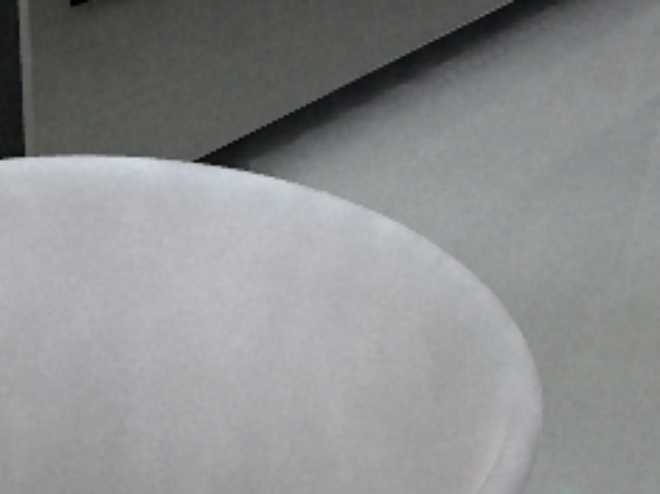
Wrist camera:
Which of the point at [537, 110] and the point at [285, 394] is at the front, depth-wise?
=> The point at [285, 394]
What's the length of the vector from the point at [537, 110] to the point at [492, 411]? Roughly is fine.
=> Around 41 cm
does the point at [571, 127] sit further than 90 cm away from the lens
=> No
